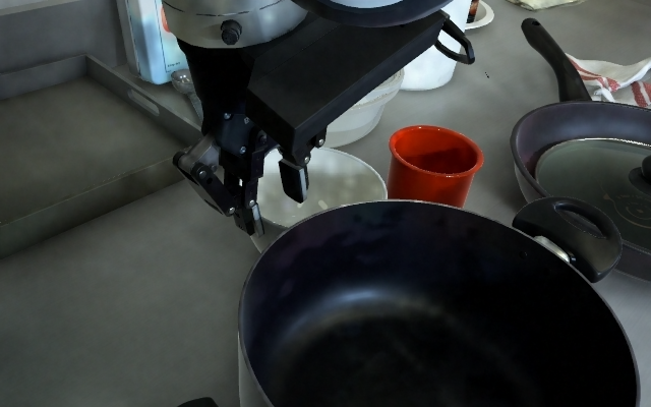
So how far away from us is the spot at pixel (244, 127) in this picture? Roughly 411 millimeters.
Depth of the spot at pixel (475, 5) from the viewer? Somewhere near 1097 millimeters.
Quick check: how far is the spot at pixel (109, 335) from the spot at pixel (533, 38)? Approximately 690 millimeters.
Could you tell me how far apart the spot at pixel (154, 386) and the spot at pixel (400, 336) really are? The distance is about 195 millimeters.
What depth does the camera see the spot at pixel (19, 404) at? It's 430 millimeters away.
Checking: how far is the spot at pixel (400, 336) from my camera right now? Estimated at 510 millimeters.
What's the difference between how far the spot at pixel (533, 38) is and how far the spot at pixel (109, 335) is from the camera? Depth difference is 391 millimeters.
